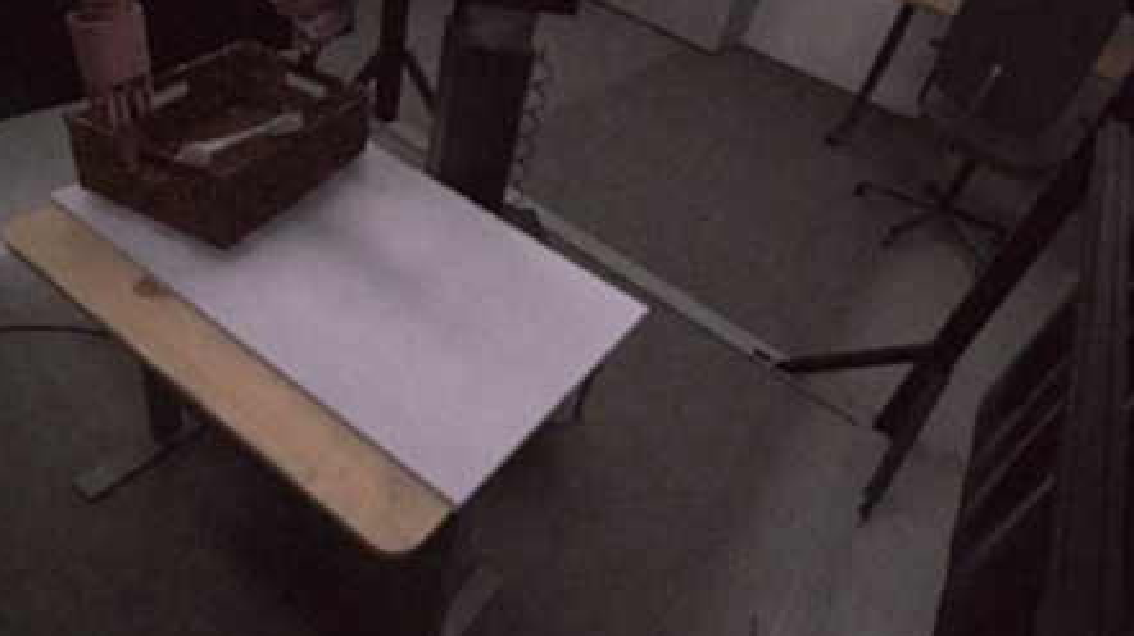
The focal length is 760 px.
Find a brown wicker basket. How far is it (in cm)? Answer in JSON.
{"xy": [245, 183], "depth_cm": 106.6}
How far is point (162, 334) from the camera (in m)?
1.00
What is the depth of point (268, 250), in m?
1.15
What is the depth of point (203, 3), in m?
2.65
